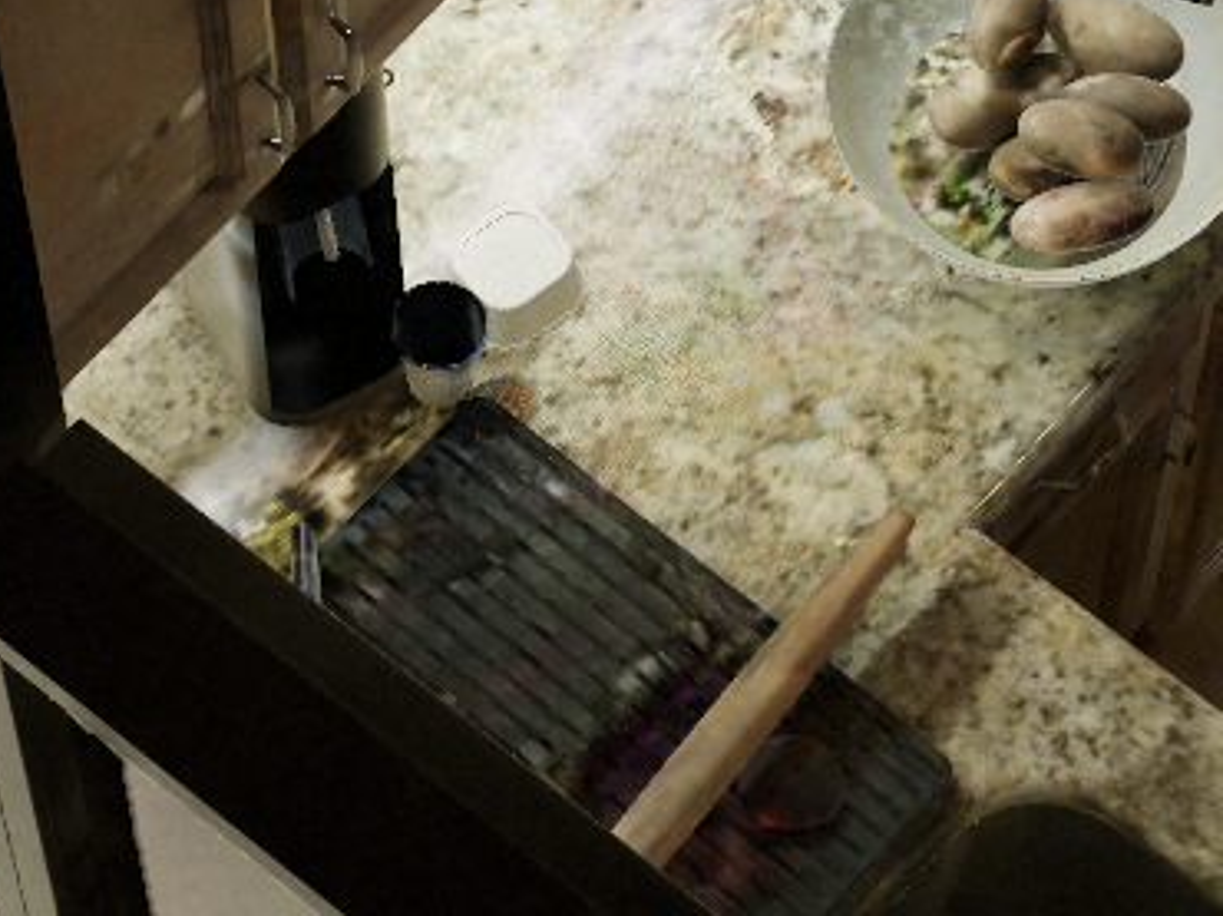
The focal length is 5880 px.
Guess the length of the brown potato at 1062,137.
0.09 metres.
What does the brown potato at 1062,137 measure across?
0.05 metres.
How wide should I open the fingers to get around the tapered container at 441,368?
0.06 metres.
